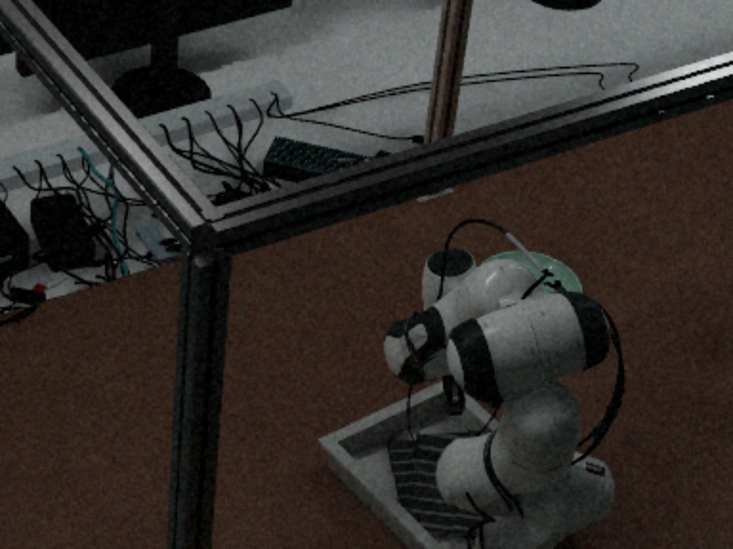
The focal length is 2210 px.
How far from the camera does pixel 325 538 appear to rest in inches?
139.62

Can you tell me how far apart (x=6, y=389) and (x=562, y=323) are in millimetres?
1214

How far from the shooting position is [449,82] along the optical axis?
406.7 centimetres

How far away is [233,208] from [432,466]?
1.428 m

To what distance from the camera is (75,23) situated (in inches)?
165.36

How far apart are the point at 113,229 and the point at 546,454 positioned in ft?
4.372

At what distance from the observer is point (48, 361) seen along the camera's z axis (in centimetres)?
379.7

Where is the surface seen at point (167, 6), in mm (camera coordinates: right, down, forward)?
(-385, -517, 4273)

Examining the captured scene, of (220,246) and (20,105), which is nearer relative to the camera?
(220,246)

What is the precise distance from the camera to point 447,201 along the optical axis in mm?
4231

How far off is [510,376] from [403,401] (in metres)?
0.848

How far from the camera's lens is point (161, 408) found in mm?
3739

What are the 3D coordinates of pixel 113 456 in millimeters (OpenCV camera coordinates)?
(-415, 300, 3643)

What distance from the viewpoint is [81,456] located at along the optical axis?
363.6 centimetres

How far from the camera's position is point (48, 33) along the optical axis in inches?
98.70

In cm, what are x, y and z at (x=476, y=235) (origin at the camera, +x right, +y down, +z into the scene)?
(20.7, -7.4, 417.4)

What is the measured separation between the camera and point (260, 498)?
141.77 inches

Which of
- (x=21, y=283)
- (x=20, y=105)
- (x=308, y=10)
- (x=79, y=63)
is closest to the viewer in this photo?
(x=79, y=63)

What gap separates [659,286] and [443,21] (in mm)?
639

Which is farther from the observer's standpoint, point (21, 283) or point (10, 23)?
point (21, 283)

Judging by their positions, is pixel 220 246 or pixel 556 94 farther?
pixel 556 94

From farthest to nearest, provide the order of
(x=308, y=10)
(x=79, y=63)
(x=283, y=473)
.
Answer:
(x=308, y=10)
(x=283, y=473)
(x=79, y=63)

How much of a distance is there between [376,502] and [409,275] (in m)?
0.615
